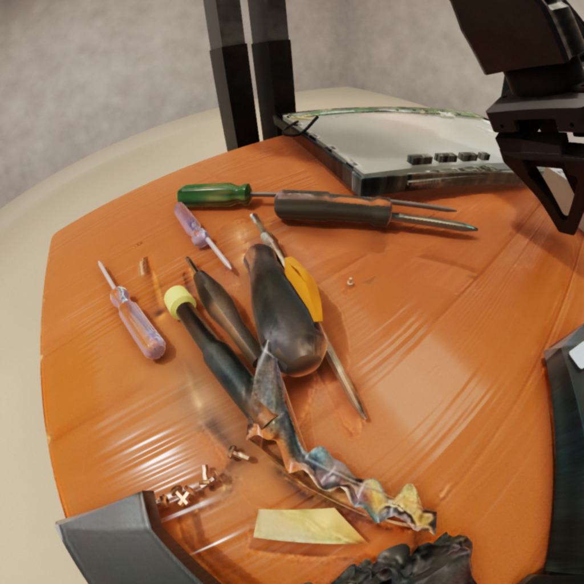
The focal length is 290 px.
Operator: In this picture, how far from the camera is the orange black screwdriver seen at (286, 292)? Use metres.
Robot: 0.115 m.
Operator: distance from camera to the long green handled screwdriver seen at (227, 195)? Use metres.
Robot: 0.198 m.
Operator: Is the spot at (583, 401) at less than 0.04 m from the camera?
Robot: No.
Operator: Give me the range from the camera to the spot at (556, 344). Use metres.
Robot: 0.095 m.
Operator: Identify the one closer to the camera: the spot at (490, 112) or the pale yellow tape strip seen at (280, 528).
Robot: The pale yellow tape strip seen at (280, 528).
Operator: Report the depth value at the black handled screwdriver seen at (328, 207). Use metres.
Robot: 0.171 m.
